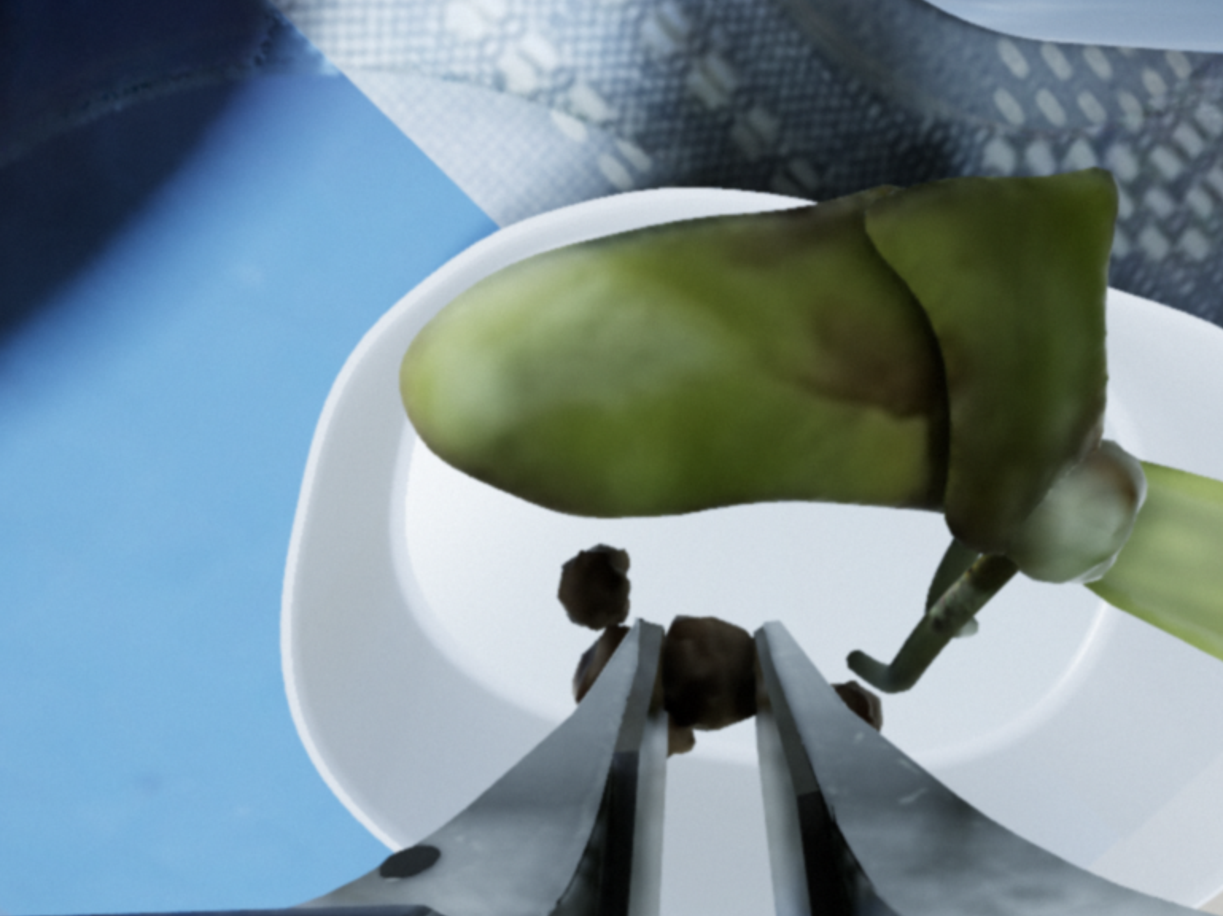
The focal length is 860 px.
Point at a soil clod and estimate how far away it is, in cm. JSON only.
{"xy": [700, 678], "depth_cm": 13.2}
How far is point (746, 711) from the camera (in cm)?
13.5
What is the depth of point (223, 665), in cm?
16.7
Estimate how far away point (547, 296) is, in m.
0.108
